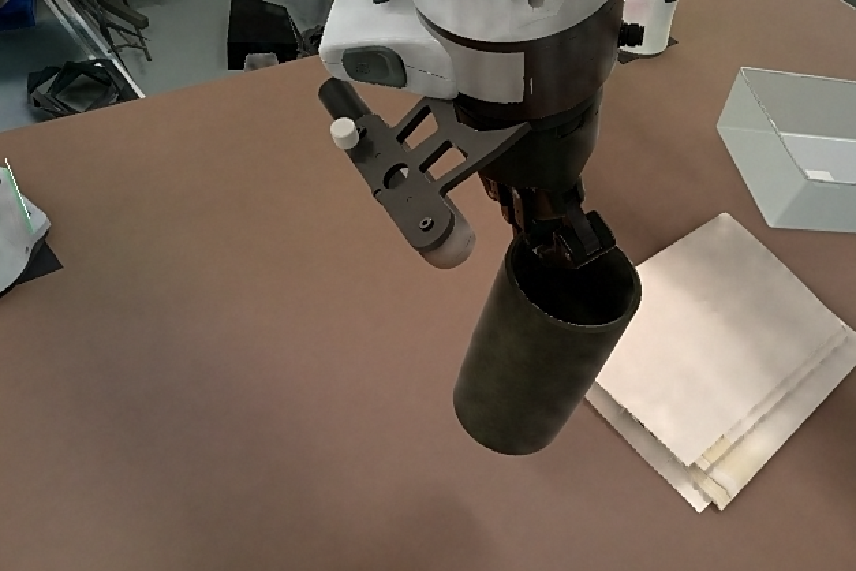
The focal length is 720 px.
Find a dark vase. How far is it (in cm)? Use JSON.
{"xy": [524, 349], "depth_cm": 45.3}
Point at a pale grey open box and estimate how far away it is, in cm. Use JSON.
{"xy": [836, 131], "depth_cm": 118.1}
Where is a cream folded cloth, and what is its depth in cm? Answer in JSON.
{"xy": [736, 400], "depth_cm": 76.0}
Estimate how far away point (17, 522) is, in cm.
55.1
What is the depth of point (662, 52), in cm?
126.1
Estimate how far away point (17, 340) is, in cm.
64.6
